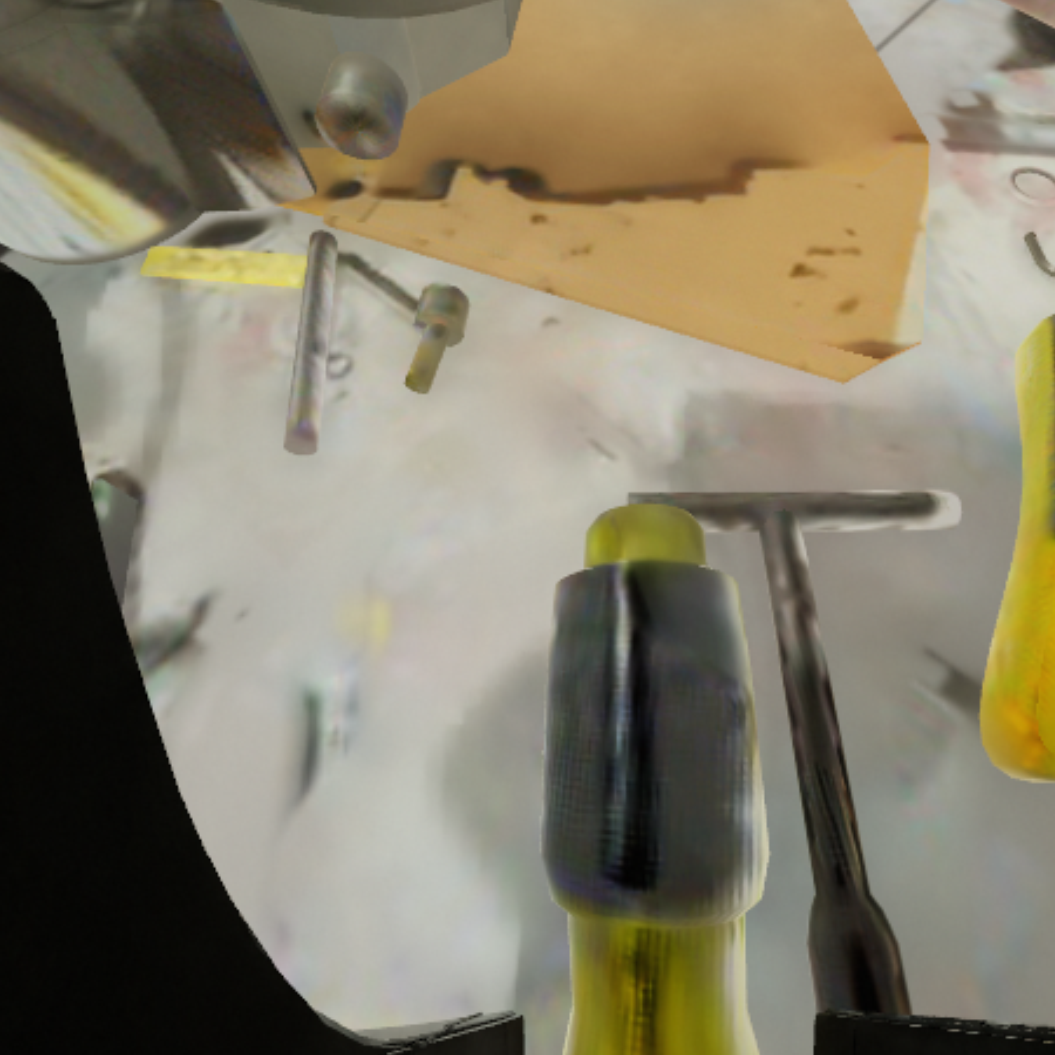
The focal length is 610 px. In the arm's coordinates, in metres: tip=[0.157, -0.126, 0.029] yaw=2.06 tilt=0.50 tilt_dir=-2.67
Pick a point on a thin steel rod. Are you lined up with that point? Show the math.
Thin steel rod: pixel (315, 357)
Spot straight below the gripper: (656, 959)
Error right in the picture: about -0.090 m
Error up in the picture: about 0.133 m
Picture right, in the arm's axes = (cos(yaw), sin(yaw)) = (cos(2.06), sin(2.06)) = (-0.470, 0.883)
Picture up, in the arm's axes = (-sin(yaw), cos(yaw)) = (-0.883, -0.470)
Move = error right * picture right + error up * picture up = -0.090 * (-0.470, 0.883) + 0.133 * (-0.883, -0.470) = (-0.075, -0.142) m
Target = tip + move = (0.157, -0.126) + (-0.075, -0.142) = (0.082, -0.268) m
Distance to move = sqrt((-0.075)^2 + (-0.142)^2) = 0.161 m
Lined up (within 0.02 m)? 0.161 >= 0.02, so no
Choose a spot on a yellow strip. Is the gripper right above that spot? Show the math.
Yellow strip: pixel (193, 259)
Spot straight below the gripper: (656, 959)
Error right in the picture: about -0.140 m
Error up in the picture: about 0.175 m
Picture right, in the arm's axes = (cos(yaw), sin(yaw)) = (cos(2.06), sin(2.06)) = (-0.470, 0.883)
Picture up, in the arm's axes = (-sin(yaw), cos(yaw)) = (-0.883, -0.470)
Move = error right * picture right + error up * picture up = -0.140 * (-0.470, 0.883) + 0.175 * (-0.883, -0.470) = (-0.089, -0.206) m
Target = tip + move = (0.157, -0.126) + (-0.089, -0.206) = (0.068, -0.332) m
Distance to move = sqrt((-0.089)^2 + (-0.206)^2) = 0.224 m
Lined up (within 0.02 m)? 0.224 >= 0.02, so no
